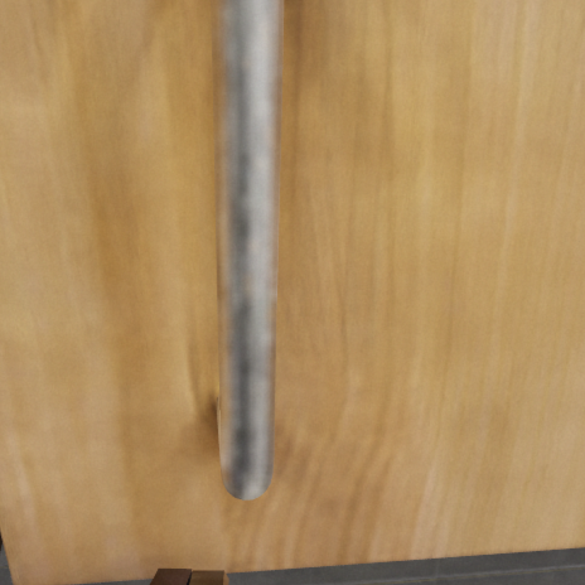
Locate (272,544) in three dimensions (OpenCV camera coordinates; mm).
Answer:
(-4, 57, 186)

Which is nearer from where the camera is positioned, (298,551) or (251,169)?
(251,169)

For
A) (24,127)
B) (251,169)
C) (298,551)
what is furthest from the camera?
(298,551)

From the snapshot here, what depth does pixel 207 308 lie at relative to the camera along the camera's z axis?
152 millimetres

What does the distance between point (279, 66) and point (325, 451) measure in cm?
9.6

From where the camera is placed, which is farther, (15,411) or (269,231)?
(15,411)

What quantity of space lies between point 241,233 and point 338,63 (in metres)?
0.04

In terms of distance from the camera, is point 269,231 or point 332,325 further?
point 332,325

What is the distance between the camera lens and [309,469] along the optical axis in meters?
0.18

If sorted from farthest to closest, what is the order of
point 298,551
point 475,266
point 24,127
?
point 298,551 > point 475,266 > point 24,127

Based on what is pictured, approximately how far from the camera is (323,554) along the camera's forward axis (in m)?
0.19

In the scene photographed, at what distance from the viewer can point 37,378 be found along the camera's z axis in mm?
156

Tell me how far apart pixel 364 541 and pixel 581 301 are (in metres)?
0.07

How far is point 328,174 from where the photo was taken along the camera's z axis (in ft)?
0.47

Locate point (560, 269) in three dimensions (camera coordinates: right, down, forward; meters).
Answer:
(0.050, -0.004, 0.157)

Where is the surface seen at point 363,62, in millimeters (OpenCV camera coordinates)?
(11, -36, 133)

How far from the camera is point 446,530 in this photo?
0.19m

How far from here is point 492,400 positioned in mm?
172

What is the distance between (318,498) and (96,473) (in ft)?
0.16

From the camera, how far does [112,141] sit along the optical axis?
5.30 inches

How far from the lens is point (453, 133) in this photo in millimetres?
141

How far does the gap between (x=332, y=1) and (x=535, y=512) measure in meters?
0.12

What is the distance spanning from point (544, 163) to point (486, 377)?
4.5 cm
